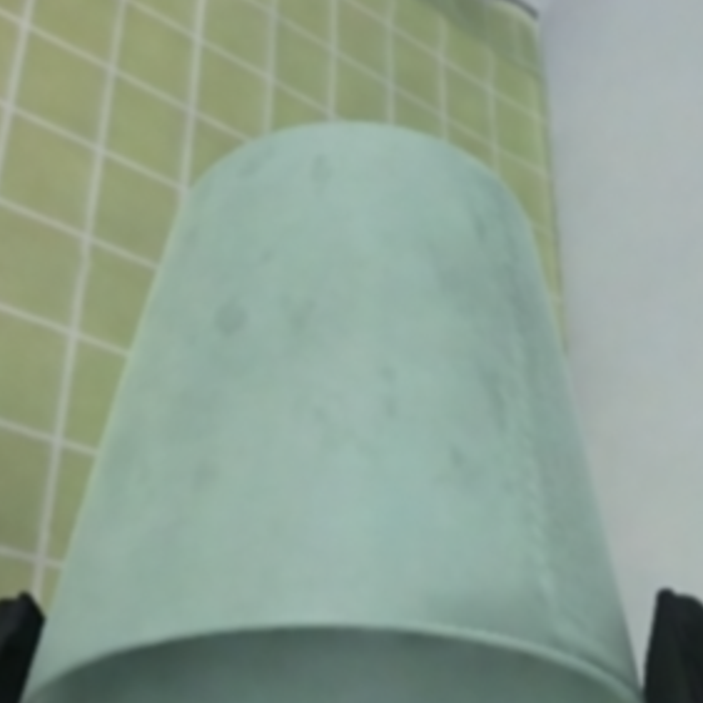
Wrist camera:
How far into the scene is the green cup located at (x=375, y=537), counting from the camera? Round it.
Approximately 11 centimetres
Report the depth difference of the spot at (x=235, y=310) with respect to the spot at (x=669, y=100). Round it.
Approximately -52 centimetres
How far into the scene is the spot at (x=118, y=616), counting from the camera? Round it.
Approximately 11 centimetres
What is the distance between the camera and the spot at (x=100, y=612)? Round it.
Approximately 12 centimetres
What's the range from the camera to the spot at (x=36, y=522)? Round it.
Approximately 40 centimetres
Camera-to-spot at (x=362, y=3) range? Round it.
Approximately 68 centimetres
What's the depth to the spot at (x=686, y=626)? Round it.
Approximately 13 centimetres
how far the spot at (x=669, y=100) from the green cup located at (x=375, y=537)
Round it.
Approximately 60 centimetres
